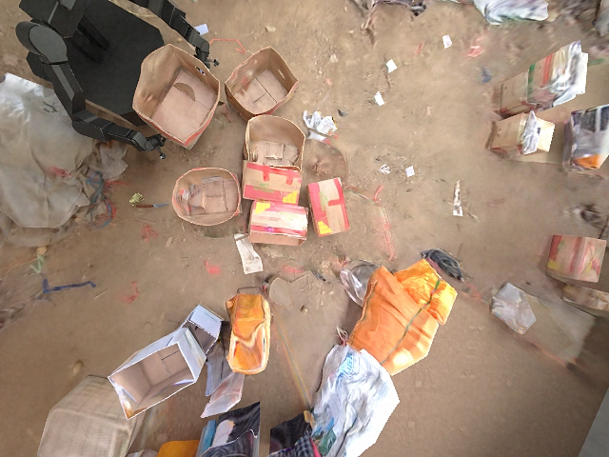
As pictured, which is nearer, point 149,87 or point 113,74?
point 149,87

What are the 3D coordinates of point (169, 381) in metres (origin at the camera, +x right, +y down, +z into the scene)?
(-0.853, 0.967, 1.435)

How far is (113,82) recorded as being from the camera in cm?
142.3

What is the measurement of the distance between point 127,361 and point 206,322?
47.7cm

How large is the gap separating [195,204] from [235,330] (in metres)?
0.977

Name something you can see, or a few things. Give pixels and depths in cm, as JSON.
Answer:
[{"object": "white carton", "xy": [142, 368], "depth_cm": 146.8}, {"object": "orange sack", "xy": [242, 312], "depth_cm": 153.7}, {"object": "crumpled white plastic wrapper", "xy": [330, 128], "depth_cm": 190.9}, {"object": "brown cardboard box", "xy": [161, 79], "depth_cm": 135.5}]

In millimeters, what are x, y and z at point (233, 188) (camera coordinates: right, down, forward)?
(-571, -326, 1825)

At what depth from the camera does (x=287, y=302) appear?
6.569 feet

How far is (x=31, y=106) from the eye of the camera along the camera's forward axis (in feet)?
4.400

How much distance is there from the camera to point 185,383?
1312 mm

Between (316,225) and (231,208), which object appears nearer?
(316,225)

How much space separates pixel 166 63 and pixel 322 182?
1184 mm

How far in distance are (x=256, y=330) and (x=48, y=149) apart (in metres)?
1.721

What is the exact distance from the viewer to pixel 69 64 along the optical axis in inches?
54.08

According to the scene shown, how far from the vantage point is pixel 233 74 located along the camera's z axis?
5.128 feet

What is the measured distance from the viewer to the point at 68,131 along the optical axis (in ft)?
4.593

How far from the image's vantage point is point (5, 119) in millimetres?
1308

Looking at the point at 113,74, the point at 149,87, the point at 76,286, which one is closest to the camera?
the point at 149,87
